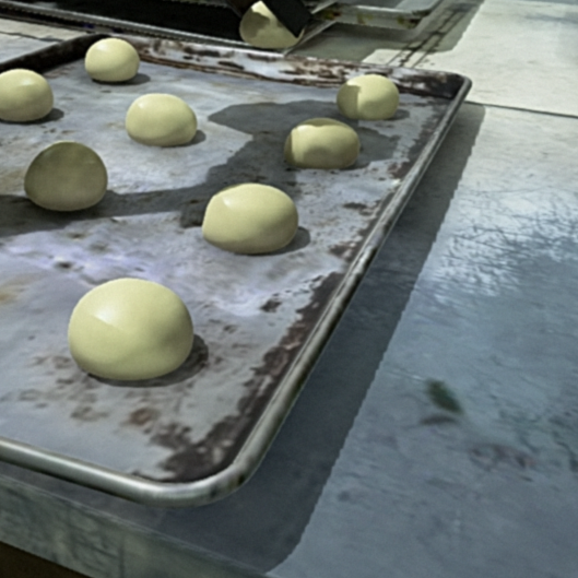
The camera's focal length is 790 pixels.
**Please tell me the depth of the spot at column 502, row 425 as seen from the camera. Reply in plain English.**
The distance between the lens and the spot at column 502, row 425 is 15 in.

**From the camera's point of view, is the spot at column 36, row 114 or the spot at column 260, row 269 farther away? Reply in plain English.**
Of the spot at column 260, row 269 and the spot at column 36, row 114, the one farther from the camera is the spot at column 36, row 114.

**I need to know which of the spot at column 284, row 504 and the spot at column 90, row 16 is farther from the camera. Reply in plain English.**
Comparing how far the spot at column 284, row 504 and the spot at column 90, row 16 are from the camera, the farther is the spot at column 90, row 16.

